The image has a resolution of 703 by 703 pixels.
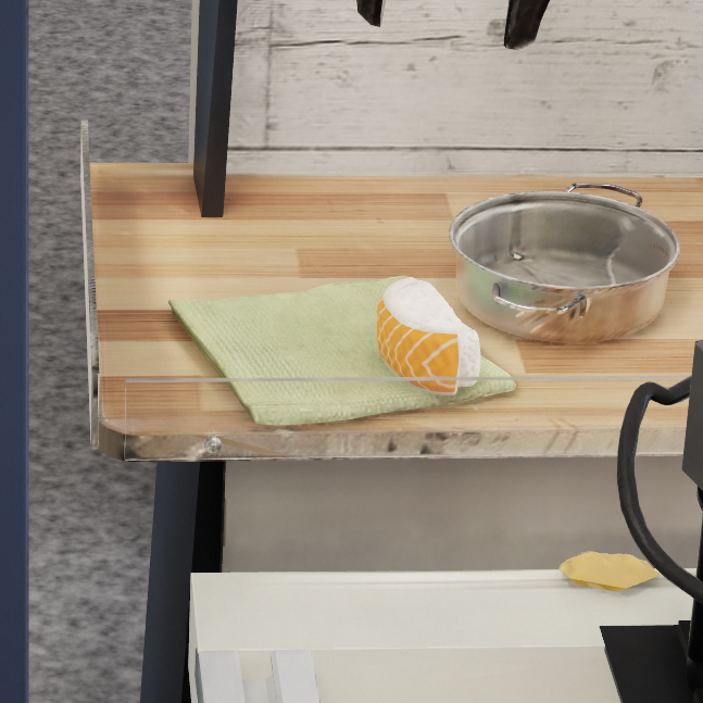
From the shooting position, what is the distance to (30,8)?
3.12 m

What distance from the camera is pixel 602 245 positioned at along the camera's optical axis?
1.39 meters

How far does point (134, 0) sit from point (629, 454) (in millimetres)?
2153

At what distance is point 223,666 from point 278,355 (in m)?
0.22

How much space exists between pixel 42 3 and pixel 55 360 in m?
0.77

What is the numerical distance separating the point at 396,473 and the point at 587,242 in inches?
6.65

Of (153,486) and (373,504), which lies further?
(153,486)

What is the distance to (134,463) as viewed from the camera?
7.574 feet

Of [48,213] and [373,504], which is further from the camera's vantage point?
[48,213]

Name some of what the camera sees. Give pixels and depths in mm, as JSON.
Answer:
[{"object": "silver metal pot", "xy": [567, 272], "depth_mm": 1379}, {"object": "toy sushi", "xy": [429, 328], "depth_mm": 1248}]

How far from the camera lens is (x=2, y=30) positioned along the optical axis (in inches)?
35.87

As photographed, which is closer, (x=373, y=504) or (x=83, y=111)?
(x=373, y=504)

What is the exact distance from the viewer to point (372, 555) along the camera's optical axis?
4.249ft

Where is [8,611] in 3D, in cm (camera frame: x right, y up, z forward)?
(-10.7, -8.1, 99.8)

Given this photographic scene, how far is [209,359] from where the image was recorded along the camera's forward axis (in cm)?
128.6

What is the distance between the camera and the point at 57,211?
8.845 ft

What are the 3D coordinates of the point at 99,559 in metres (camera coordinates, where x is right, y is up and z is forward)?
(-0.172, -0.142, 2.186)

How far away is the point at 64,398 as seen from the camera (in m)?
2.39
